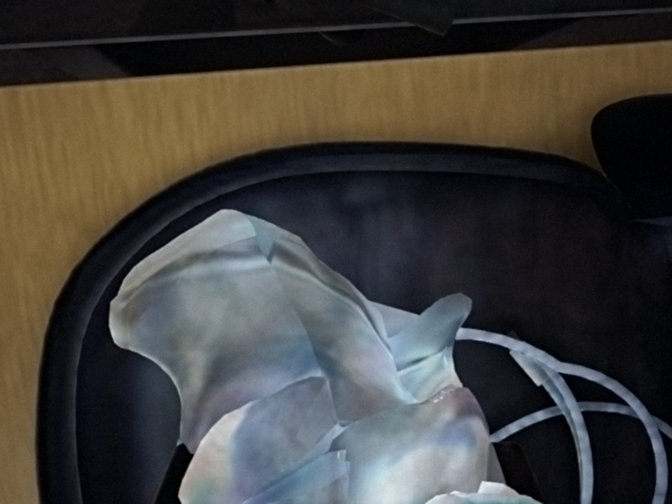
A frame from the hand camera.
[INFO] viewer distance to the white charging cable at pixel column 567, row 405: 27cm
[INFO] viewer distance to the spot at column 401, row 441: 13cm
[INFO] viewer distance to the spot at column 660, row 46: 33cm
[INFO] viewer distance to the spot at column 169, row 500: 12cm
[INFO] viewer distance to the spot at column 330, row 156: 27cm
